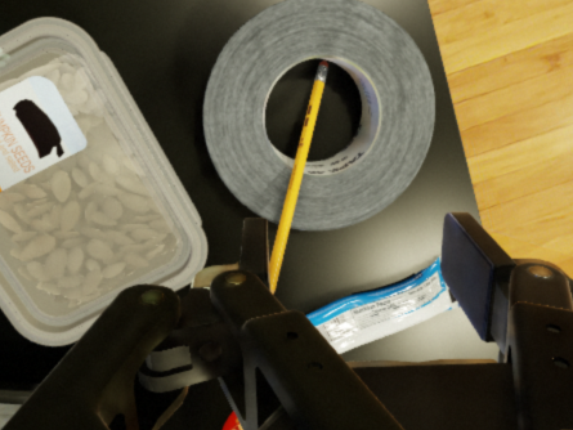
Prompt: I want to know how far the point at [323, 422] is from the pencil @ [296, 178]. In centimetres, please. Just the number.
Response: 28.0

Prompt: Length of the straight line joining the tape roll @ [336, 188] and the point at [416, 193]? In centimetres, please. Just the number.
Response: 9.1

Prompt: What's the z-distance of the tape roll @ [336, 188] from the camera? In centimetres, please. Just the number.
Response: 36.3

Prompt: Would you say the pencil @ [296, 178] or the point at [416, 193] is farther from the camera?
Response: point at [416, 193]

